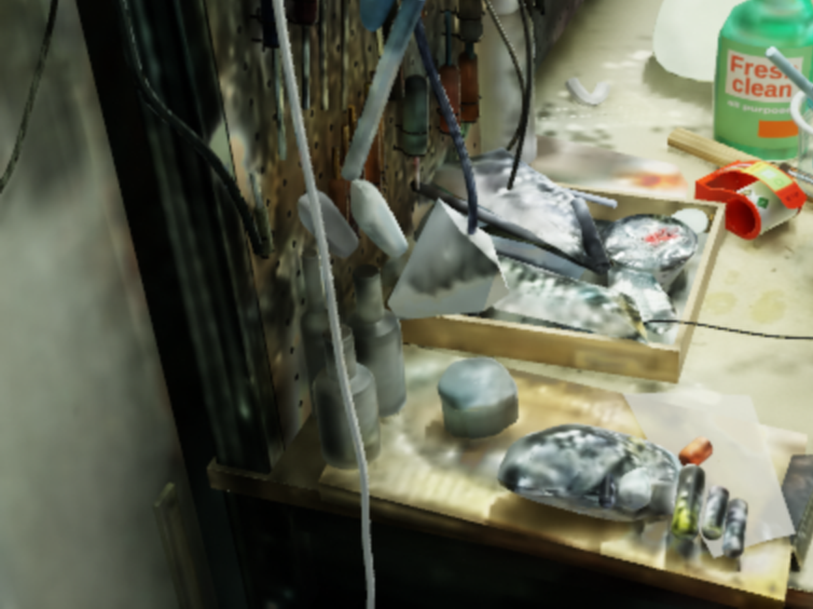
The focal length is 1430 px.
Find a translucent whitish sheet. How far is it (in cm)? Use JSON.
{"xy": [690, 434], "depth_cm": 102.5}
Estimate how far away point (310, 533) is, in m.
1.088
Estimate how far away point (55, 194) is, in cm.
87.3
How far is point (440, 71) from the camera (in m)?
1.212
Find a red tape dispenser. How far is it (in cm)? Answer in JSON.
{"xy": [757, 211], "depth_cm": 123.4}
